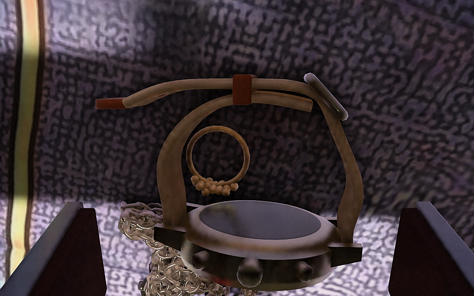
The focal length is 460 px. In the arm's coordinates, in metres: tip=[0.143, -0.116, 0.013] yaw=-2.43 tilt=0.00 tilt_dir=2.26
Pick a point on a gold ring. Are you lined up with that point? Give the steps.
Gold ring: pixel (216, 185)
Where the gripper would land: (247, 234)
Gap right in the picture ≈ -0.008 m
Gap up in the picture ≈ -0.003 m
Picture right, in the arm's axes = (cos(yaw), sin(yaw)) = (cos(-2.43), sin(-2.43)) = (-0.757, -0.653)
Picture up, in the arm's axes = (-sin(yaw), cos(yaw)) = (0.653, -0.757)
Move = gap right × picture right + gap up × picture up = -0.008 × (-0.757, -0.653) + (-0.003) × (0.653, -0.757) = (0.004, 0.007) m
Goal = tip + move = (0.143, -0.116) + (0.004, 0.007) = (0.147, -0.109) m
Length of the move = √(0.004² + 0.007²) = 0.008 m
Lined up (within 0.02 m)? 0.008 < 0.02, so yes
